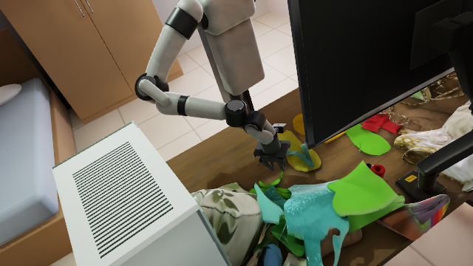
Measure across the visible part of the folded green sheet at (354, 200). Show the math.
Real size ≈ 14.6 cm
Edges: (336, 213), (385, 181)
Apparent size = sqrt((385 - 336)^2 + (213 - 181)^2) = 59 px
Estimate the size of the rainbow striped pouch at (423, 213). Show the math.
Real size ≈ 15.1 cm
Edges: (394, 230), (449, 200)
Apparent size = sqrt((449 - 394)^2 + (230 - 200)^2) = 63 px
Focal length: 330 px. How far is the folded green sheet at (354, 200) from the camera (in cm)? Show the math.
Depth = focal length * real size / apparent size = 330 * 14.6 / 59 = 81.7 cm
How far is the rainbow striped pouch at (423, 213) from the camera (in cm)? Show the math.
Depth = focal length * real size / apparent size = 330 * 15.1 / 63 = 79.1 cm
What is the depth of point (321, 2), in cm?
48.7
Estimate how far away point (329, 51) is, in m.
0.537
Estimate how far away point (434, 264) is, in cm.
146.4
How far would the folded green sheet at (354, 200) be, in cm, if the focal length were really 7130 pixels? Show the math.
Depth = focal length * real size / apparent size = 7130 * 14.6 / 59 = 1764.4 cm
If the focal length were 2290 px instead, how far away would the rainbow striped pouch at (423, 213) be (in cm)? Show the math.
Depth = focal length * real size / apparent size = 2290 * 15.1 / 63 = 548.9 cm
